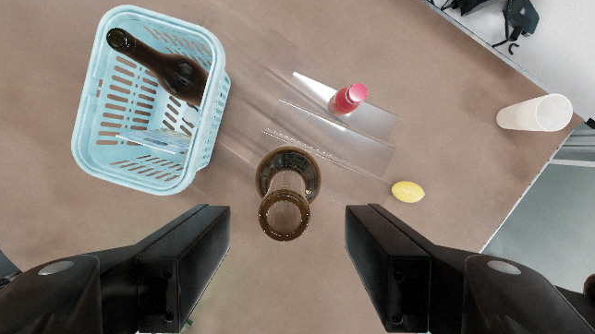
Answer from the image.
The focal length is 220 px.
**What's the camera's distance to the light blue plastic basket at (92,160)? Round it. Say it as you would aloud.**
Forty-two centimetres.

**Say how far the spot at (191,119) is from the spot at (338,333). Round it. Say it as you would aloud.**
Seventy-two centimetres.

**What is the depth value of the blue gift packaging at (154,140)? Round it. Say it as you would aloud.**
Fifty centimetres.

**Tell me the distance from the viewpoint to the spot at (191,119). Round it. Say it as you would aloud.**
Fifty-six centimetres.

